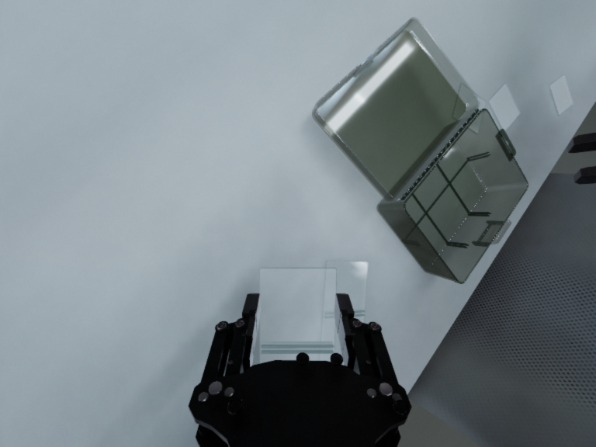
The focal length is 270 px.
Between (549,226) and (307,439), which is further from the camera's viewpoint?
(549,226)

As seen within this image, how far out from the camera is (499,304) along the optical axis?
0.38 m

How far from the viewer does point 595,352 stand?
30.3cm

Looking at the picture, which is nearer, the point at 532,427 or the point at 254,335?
the point at 254,335

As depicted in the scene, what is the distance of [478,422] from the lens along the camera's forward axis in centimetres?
28.2

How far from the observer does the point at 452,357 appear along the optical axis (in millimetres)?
345

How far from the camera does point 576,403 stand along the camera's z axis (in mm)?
276

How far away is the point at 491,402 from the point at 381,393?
28.1 cm

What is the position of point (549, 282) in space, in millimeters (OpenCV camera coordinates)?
(347, 81, 369)

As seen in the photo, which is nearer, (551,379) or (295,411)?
(295,411)

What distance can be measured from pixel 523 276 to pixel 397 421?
15.91 inches

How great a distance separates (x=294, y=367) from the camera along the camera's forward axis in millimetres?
123

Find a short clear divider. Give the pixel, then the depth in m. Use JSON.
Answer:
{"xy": [555, 88], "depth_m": 0.421}

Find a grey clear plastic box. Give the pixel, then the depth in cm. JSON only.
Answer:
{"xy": [441, 201], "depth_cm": 33.3}

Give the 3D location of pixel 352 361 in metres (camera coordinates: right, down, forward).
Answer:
(0.028, 0.070, 0.137)

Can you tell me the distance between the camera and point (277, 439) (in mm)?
97

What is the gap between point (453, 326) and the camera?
1.246 feet

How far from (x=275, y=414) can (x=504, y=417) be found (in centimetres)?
31.3
